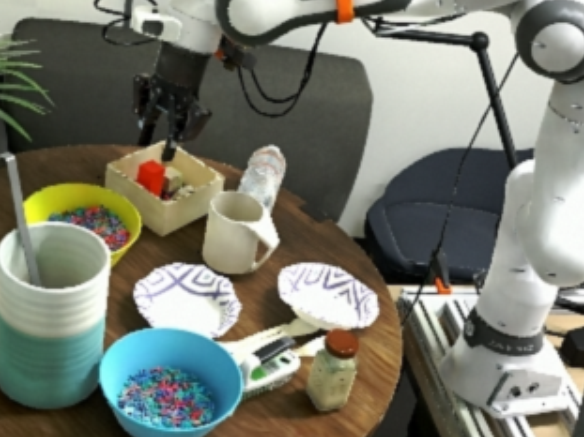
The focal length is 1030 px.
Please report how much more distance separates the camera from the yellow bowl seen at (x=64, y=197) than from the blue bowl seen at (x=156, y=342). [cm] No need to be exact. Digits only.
21
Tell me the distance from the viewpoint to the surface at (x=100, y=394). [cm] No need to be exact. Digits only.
129
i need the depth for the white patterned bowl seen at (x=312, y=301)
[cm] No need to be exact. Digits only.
151
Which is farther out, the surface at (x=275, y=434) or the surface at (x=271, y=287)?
surface at (x=271, y=287)
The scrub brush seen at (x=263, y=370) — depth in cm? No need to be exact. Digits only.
134
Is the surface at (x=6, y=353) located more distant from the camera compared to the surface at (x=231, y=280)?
nope
